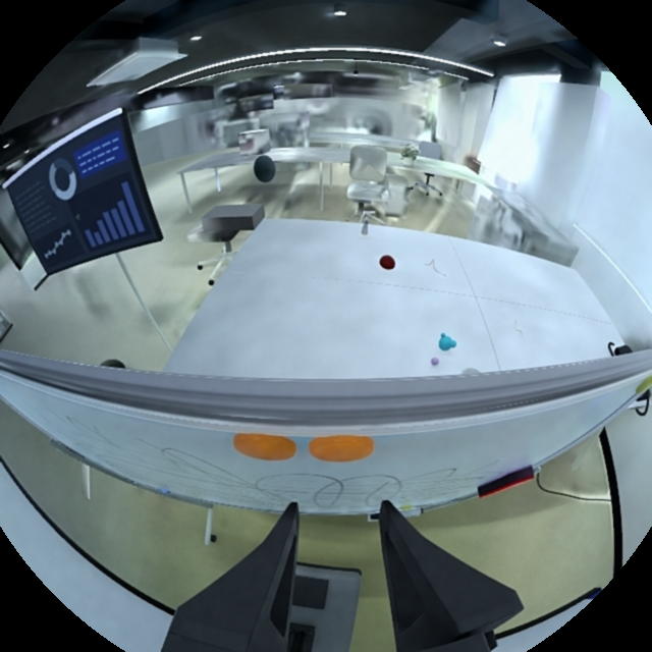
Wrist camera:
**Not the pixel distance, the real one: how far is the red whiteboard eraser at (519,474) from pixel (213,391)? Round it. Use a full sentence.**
Taking depth into account, the red whiteboard eraser at (519,474) and pixel (213,391) are 38 cm apart.

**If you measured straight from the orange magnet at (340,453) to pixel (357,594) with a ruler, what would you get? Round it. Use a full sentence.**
The 3D distance between the orange magnet at (340,453) and pixel (357,594) comes to 119 cm.

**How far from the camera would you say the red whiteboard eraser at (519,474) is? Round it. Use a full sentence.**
The red whiteboard eraser at (519,474) has a depth from the camera of 25 cm.

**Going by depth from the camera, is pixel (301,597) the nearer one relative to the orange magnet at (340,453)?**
No

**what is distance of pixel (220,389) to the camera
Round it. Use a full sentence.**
The photo places pixel (220,389) at a depth of 9 cm.

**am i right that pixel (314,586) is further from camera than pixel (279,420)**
Yes

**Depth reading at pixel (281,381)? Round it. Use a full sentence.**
Pixel (281,381) sits 9 cm from the camera.

